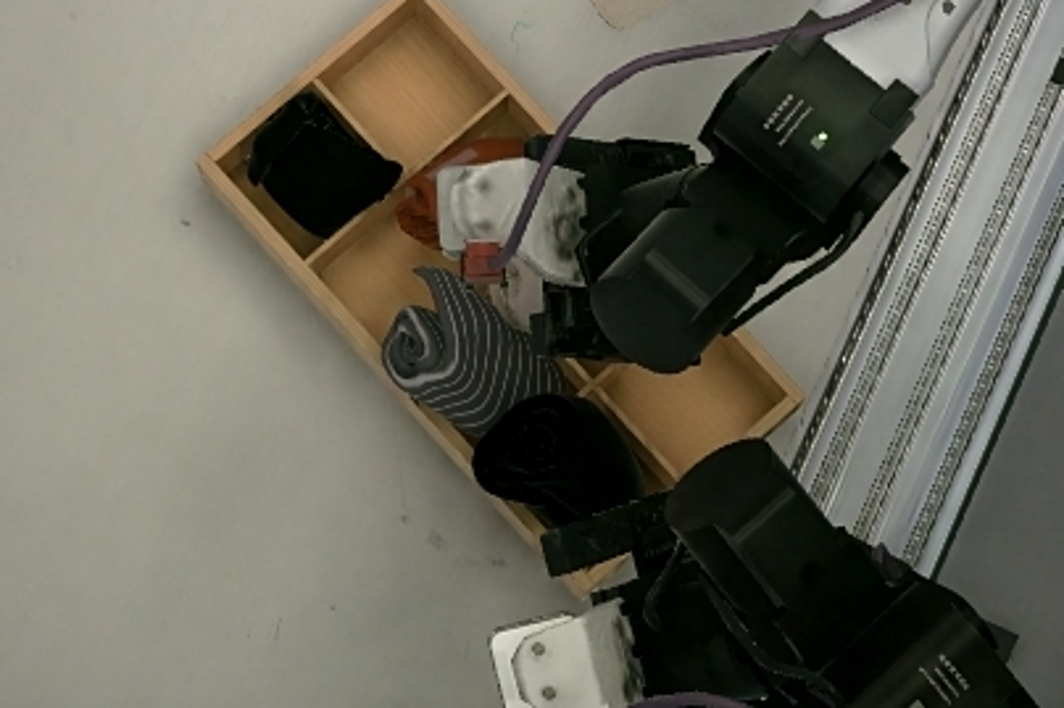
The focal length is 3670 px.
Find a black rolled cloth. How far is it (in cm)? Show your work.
Location: (559, 475)
Edge pixels: (479, 486), (621, 433)
Size in pixels = sqrt((621 - 479)^2 + (486 - 433)^2) = 152 px
Real size ≈ 8.2 cm
Depth = focal length * real size / size in pixels = 3670 * 8.2 / 152 = 198.0 cm
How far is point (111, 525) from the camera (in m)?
1.964
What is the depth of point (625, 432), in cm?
195.3
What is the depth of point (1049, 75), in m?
2.023
